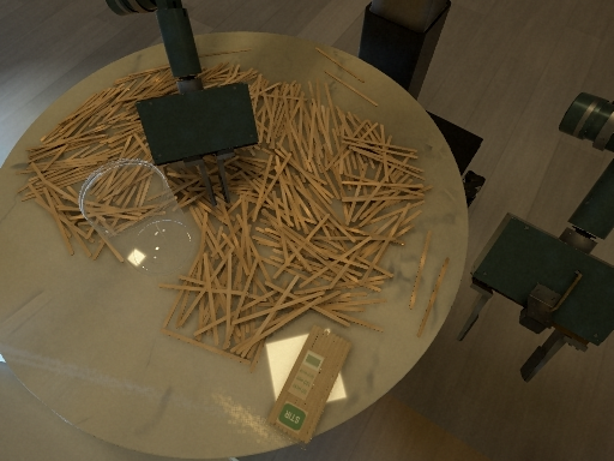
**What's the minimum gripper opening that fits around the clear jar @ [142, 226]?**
I'd estimate 103 millimeters.

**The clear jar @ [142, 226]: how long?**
It measures roughly 175 millimeters.

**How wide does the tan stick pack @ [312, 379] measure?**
I'd put it at 60 millimeters.

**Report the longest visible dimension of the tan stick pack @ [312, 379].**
That's around 145 millimeters.

